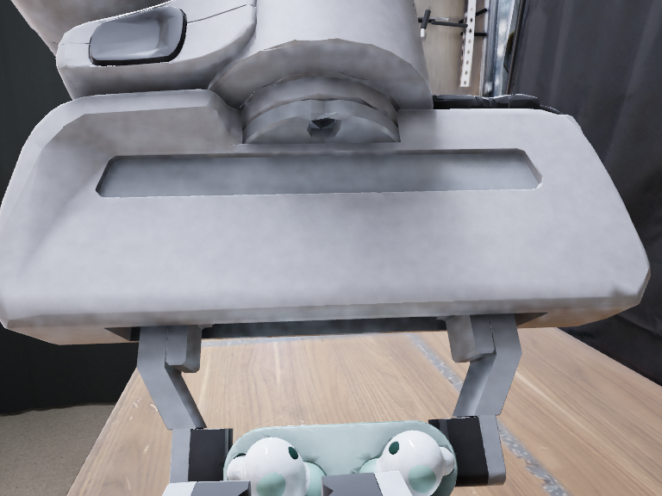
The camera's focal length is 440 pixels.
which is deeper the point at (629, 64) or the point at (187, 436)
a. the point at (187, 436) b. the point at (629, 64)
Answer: b
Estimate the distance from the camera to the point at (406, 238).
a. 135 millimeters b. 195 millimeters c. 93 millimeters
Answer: a
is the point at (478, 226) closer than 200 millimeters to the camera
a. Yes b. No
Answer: a
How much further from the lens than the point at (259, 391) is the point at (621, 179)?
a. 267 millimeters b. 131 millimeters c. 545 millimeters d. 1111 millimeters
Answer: b
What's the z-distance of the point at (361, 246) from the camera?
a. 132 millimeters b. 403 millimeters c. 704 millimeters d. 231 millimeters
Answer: a
